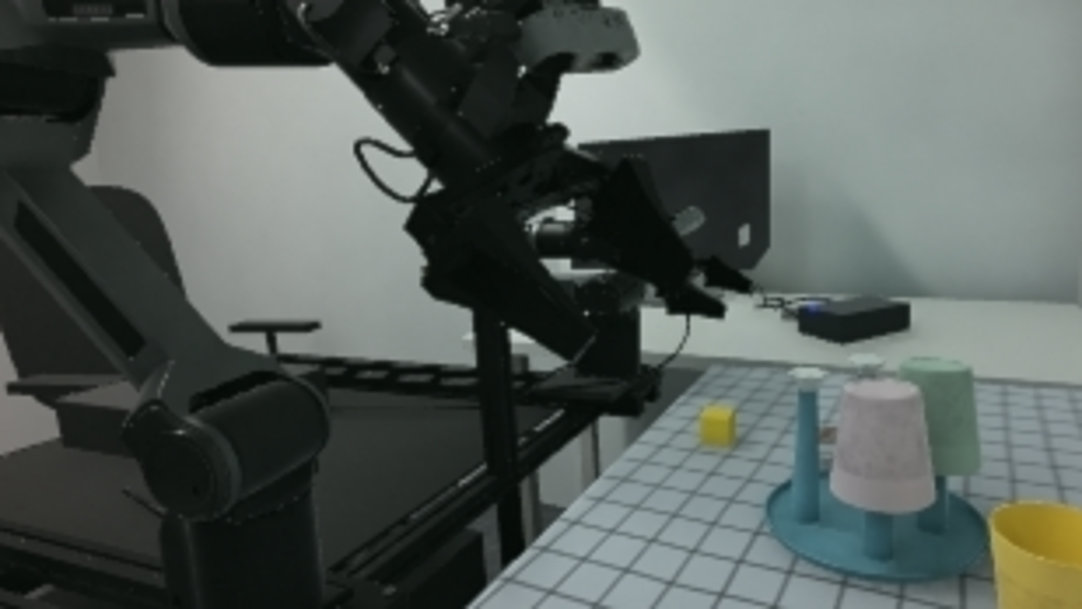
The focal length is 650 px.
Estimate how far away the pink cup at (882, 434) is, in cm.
47.4
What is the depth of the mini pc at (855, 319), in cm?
124.8
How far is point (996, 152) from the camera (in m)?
1.446
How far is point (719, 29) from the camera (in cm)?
167.5
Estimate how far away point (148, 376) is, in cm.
39.7
